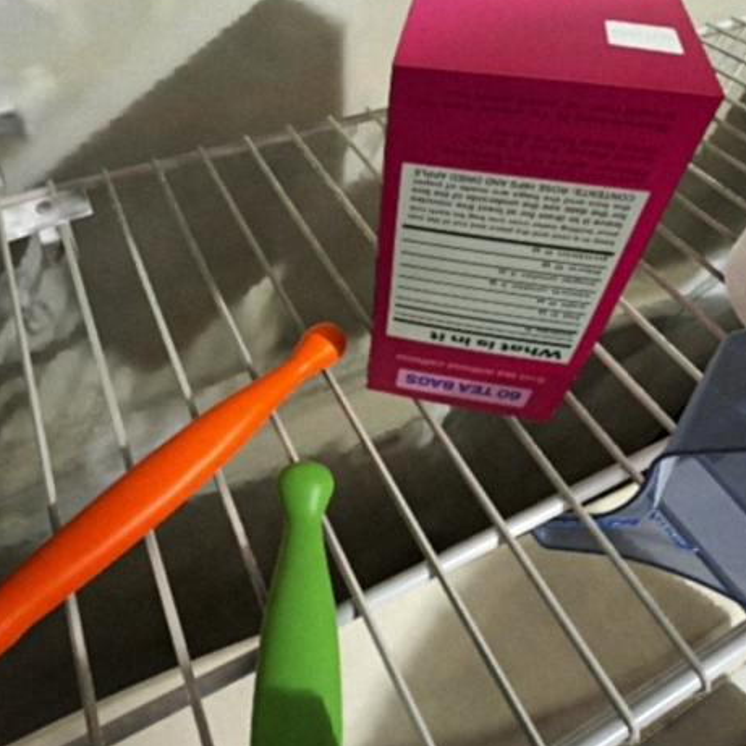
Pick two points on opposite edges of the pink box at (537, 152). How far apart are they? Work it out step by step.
Real span ≈ 6.6 cm
Opposite edges: (385, 137), (686, 167)
Span in the image = √((686 - 385)² + (167 - 137)²) = 302 px
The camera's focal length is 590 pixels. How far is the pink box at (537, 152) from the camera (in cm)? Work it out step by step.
Depth = focal length · real span / span in the image = 590 · 6.6 / 302 = 12.9 cm
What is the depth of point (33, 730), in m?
0.982
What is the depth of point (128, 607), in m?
0.794
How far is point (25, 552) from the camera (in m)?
0.581
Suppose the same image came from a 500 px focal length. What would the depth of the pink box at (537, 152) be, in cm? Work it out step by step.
Depth = focal length · real span / span in the image = 500 · 6.6 / 302 = 10.9 cm
